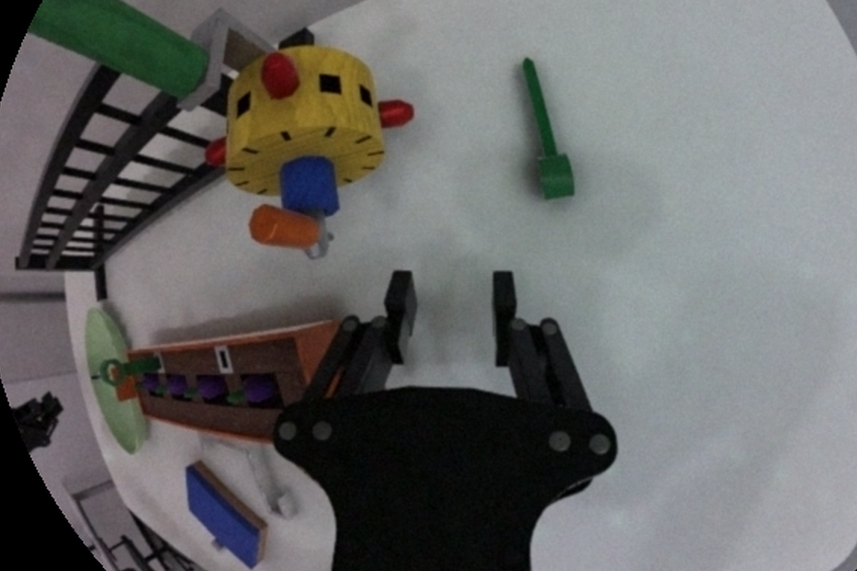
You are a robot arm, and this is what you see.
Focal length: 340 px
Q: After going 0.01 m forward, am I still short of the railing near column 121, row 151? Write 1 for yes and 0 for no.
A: 1
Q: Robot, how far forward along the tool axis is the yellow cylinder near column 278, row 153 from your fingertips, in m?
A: 0.010
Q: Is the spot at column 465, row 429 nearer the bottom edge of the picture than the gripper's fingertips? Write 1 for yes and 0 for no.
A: 1
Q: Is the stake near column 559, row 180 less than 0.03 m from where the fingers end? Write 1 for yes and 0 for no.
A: 0
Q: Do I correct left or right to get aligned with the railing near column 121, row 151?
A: left
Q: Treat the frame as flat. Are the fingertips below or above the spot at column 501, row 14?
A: below
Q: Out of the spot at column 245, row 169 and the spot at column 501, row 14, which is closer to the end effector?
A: spot at column 245, row 169
